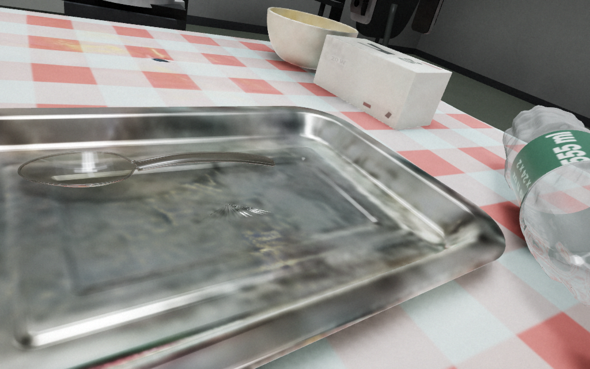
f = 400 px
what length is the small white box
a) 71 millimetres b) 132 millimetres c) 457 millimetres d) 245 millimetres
b
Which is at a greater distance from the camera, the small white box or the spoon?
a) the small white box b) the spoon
a
